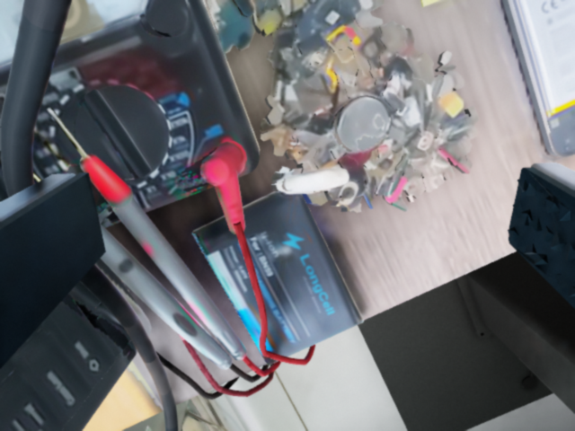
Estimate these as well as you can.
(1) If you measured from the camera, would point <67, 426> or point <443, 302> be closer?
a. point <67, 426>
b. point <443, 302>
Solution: a
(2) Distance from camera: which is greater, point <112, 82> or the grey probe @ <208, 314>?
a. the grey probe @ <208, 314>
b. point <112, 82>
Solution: a
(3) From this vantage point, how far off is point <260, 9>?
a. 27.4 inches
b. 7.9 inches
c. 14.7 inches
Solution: b
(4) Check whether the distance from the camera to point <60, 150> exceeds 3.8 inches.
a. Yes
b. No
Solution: a
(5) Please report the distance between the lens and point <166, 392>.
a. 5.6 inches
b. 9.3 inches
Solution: b
